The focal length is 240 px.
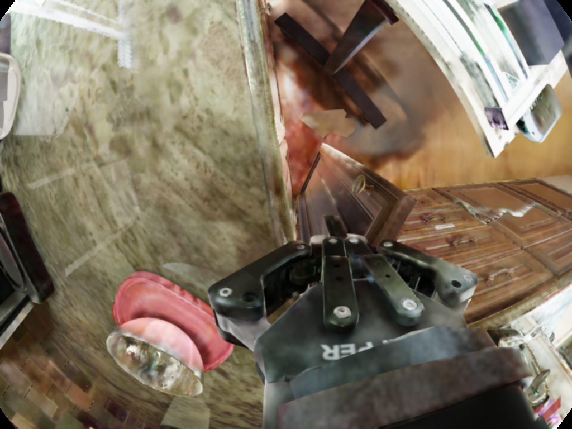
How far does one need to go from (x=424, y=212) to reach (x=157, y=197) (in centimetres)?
85.3

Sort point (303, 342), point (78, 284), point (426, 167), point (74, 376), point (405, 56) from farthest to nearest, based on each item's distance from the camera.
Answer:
point (426, 167) > point (405, 56) > point (74, 376) > point (78, 284) > point (303, 342)

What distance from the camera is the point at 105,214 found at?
19.7cm

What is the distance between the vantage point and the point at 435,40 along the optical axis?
21.9cm

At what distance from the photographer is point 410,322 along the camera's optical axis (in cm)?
6.8

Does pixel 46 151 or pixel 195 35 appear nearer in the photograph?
pixel 195 35

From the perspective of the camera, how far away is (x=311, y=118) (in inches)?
39.53

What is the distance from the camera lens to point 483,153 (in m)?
1.011

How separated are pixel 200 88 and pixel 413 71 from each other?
116.3 centimetres

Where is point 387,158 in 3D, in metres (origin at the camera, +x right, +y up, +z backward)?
(0.491, 0.269, -1.062)

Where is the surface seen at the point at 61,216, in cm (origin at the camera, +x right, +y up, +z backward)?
(-27.7, -0.2, -20.1)

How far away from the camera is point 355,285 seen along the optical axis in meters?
0.095

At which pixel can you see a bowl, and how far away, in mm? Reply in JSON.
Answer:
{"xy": [155, 360], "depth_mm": 242}

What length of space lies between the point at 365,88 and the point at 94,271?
1139 millimetres

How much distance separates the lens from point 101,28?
12.6 centimetres

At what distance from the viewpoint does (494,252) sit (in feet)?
1.527

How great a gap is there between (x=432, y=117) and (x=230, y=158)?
46.95 inches
